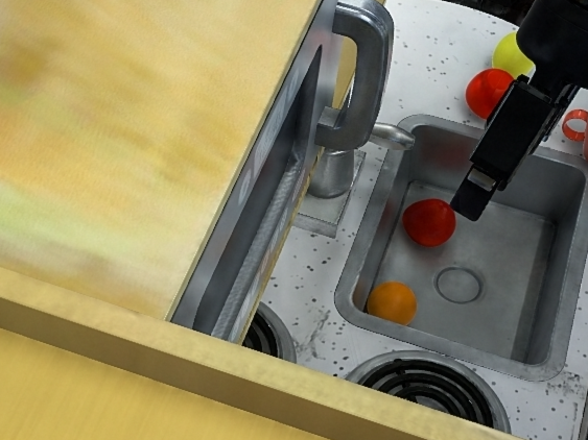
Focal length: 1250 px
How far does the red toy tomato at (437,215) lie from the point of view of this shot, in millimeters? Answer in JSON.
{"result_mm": 1118}

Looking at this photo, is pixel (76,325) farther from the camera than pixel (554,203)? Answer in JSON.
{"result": false}

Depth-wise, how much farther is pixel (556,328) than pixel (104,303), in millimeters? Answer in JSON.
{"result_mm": 585}

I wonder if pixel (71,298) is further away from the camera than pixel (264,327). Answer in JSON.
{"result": false}

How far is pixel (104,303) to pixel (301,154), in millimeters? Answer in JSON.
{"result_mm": 309}

